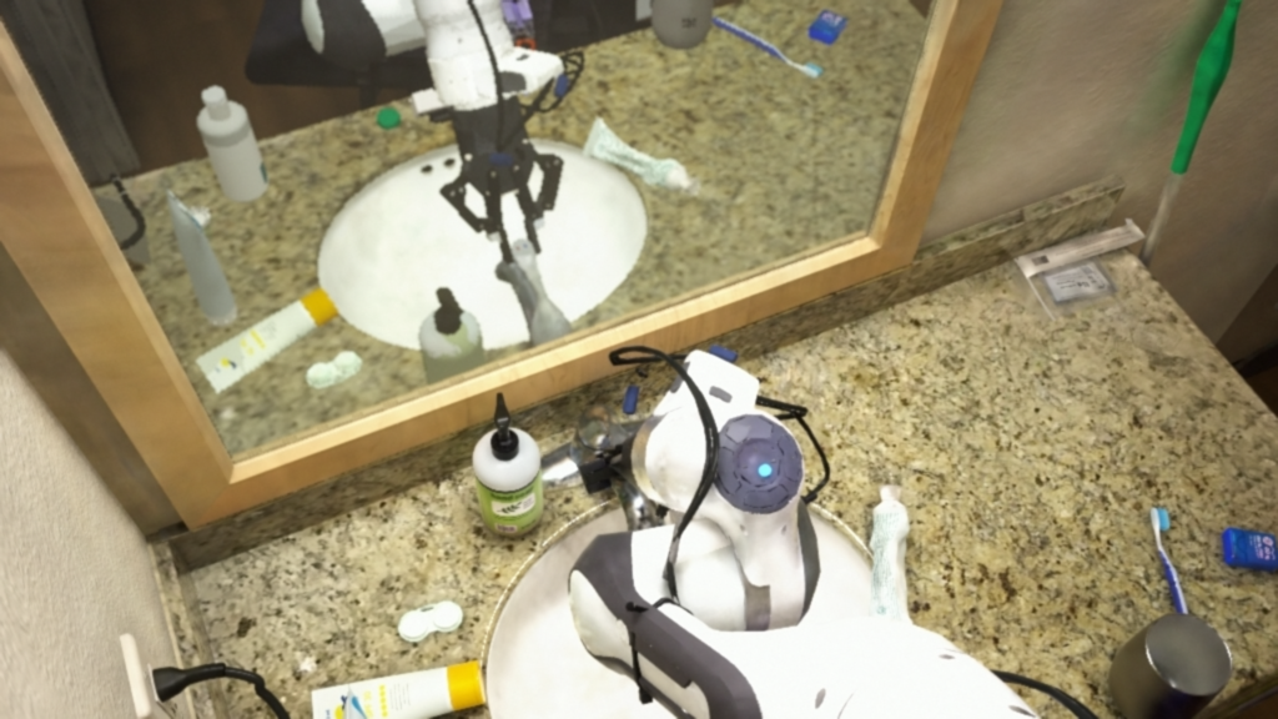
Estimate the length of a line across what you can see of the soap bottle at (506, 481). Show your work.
Actual size ≈ 6.4 cm
Edges: (477, 484), (541, 479)
Size in the image = √((541 - 477)² + (484 - 479)²) = 64 px
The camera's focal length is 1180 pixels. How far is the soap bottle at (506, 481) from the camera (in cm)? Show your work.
Depth = focal length × actual size / size in the image = 1180 × 6.4 / 64 = 118.0 cm
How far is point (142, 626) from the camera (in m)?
1.00
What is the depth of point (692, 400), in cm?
95.4
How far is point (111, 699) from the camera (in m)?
0.82
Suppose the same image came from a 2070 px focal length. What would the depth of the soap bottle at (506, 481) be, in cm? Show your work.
Depth = focal length × actual size / size in the image = 2070 × 6.4 / 64 = 207.0 cm
